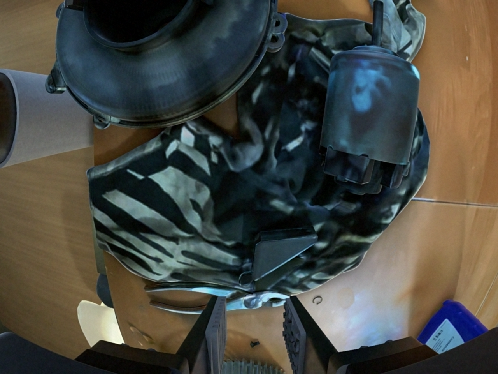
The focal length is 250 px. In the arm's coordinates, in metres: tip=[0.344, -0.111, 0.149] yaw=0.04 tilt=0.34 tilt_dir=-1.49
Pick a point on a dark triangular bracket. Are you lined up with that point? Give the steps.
Dark triangular bracket: pixel (267, 257)
Where the gripper would land: (250, 229)
Error right in the image ~ 0.013 m
Error up in the image ~ -0.018 m
Image right, in the arm's axes = (cos(yaw), sin(yaw)) = (cos(0.04), sin(0.04)) = (0.999, 0.040)
Image up, in the arm's axes = (-sin(yaw), cos(yaw)) = (-0.040, 0.999)
Move = error right * image right + error up * image up = 0.013 * (0.999, 0.040) + (-0.018) * (-0.040, 0.999) = (0.014, -0.017) m
Goal = tip + move = (0.344, -0.111) + (0.014, -0.017) = (0.358, -0.128) m
Distance to move = sqrt(0.014**2 + (-0.017)**2) = 0.022 m
Lined up (within 0.02 m)? 0.022 >= 0.02, so no
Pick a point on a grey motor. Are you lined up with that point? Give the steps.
Grey motor: pixel (353, 115)
Where the gripper would land: (250, 229)
Error right in the image ~ 0.060 m
Error up in the image ~ 0.098 m
Image right, in the arm's axes = (cos(yaw), sin(yaw)) = (cos(0.04), sin(0.04)) = (0.999, 0.040)
Image up, in the arm's axes = (-sin(yaw), cos(yaw)) = (-0.040, 0.999)
Move = error right * image right + error up * image up = 0.060 * (0.999, 0.040) + 0.098 * (-0.040, 0.999) = (0.056, 0.100) m
Goal = tip + move = (0.344, -0.111) + (0.056, 0.100) = (0.400, -0.011) m
Distance to move = sqrt(0.056**2 + 0.100**2) = 0.115 m
Lined up (within 0.02 m)? 0.115 >= 0.02, so no
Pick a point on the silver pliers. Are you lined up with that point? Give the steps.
Silver pliers: pixel (238, 296)
Where the gripper would land: (250, 229)
Error right in the image ~ -0.012 m
Error up in the image ~ -0.079 m
Image right, in the arm's axes = (cos(yaw), sin(yaw)) = (cos(0.04), sin(0.04)) = (0.999, 0.040)
Image up, in the arm's axes = (-sin(yaw), cos(yaw)) = (-0.040, 0.999)
Move = error right * image right + error up * image up = -0.012 * (0.999, 0.040) + (-0.079) * (-0.040, 0.999) = (-0.009, -0.079) m
Goal = tip + move = (0.344, -0.111) + (-0.009, -0.079) = (0.335, -0.190) m
Distance to move = sqrt((-0.009)**2 + (-0.079)**2) = 0.080 m
Lined up (within 0.02 m)? 0.080 >= 0.02, so no
